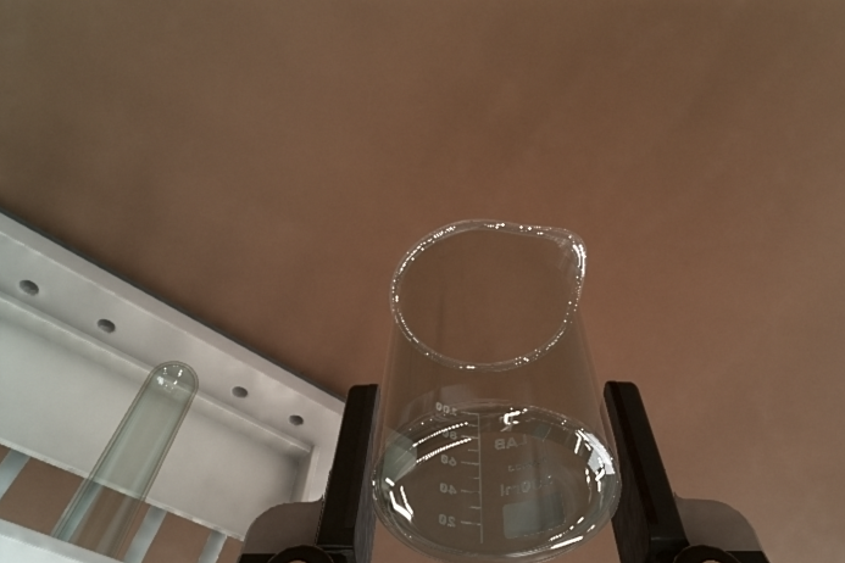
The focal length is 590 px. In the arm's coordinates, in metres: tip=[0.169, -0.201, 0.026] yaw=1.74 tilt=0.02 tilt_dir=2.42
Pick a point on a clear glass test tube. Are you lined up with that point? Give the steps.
Clear glass test tube: at (126, 475)
Spot straight below the gripper: (475, 211)
Offset right in the picture: about -0.111 m
Offset up in the picture: about -0.055 m
Picture right, in the arm's axes = (cos(yaw), sin(yaw)) = (cos(1.74), sin(1.74)) = (-0.168, 0.986)
Picture up, in the arm's axes = (-sin(yaw), cos(yaw)) = (-0.986, -0.168)
Move = offset right * picture right + offset up * picture up = -0.111 * (-0.168, 0.986) + (-0.055) * (-0.986, -0.168) = (0.073, -0.100) m
Target = tip + move = (0.169, -0.201) + (0.073, -0.100) = (0.242, -0.301) m
Distance to move = sqrt(0.073^2 + (-0.100)^2) = 0.124 m
Lined up (within 0.02 m)? 0.124 >= 0.02, so no
